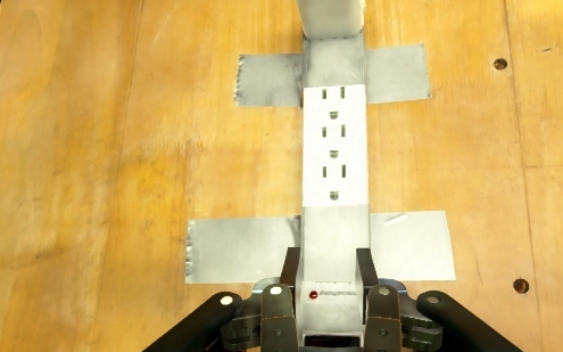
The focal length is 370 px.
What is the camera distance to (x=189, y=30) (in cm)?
34.1

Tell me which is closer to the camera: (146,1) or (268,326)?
(268,326)

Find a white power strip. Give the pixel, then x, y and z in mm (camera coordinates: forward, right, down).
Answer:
(336,108), at (253, 39, -45)

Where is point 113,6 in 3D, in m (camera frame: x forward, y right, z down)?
(0.371, -0.149, -0.151)

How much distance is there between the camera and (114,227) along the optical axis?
0.981ft

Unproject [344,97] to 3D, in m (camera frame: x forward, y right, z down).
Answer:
(0.257, 0.045, -0.053)

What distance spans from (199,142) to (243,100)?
0.159ft

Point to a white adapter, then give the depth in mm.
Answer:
(336,11), 246 mm

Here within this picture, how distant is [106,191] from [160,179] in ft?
0.15

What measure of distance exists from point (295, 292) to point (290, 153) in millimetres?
143

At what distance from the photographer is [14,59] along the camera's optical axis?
379mm

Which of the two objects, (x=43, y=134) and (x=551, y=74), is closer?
(x=551, y=74)

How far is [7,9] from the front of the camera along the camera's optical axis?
1.319 feet

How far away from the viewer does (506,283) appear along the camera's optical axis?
21.4 cm

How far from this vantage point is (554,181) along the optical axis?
0.23m

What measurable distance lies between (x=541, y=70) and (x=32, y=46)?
0.43 m

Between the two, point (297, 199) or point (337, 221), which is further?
point (297, 199)

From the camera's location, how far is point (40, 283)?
0.30 m

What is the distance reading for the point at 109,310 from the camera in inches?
10.94
